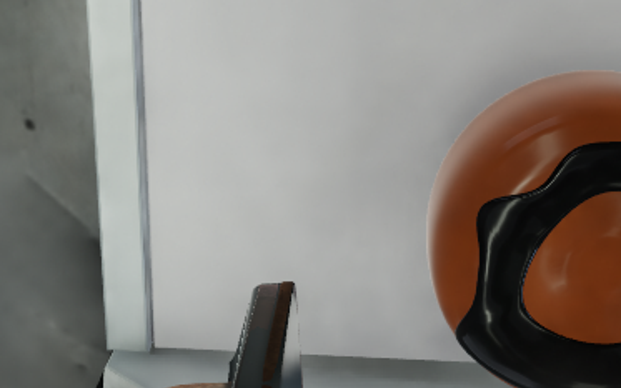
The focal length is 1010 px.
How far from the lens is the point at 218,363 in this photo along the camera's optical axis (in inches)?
8.23

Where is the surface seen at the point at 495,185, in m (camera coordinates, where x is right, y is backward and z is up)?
(0.031, -0.166, 0.001)

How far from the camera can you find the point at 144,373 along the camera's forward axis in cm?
20.2

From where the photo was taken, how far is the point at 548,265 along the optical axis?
17.1cm

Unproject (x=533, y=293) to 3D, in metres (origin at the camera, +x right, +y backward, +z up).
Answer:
(0.038, -0.172, -0.017)

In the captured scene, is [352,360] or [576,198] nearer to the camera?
[576,198]

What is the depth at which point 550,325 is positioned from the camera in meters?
0.173

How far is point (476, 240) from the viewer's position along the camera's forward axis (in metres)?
0.169

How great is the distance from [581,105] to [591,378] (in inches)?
1.89

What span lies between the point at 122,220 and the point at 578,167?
0.088 metres

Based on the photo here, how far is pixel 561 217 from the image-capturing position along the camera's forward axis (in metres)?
0.166

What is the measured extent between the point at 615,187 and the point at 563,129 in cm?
1.3

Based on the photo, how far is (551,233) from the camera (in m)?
0.168

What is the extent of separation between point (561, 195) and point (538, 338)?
0.087 feet

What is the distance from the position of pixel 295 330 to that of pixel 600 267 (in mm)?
56

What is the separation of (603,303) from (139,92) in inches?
3.64

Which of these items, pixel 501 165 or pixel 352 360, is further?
pixel 352 360

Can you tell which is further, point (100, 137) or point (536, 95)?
point (100, 137)

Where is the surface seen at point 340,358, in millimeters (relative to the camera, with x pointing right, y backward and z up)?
(6, -217, -35)

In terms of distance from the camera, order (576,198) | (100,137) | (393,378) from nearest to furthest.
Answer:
(576,198), (100,137), (393,378)

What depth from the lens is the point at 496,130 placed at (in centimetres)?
16.9

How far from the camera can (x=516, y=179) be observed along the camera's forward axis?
165mm

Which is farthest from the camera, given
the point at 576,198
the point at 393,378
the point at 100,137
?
the point at 393,378
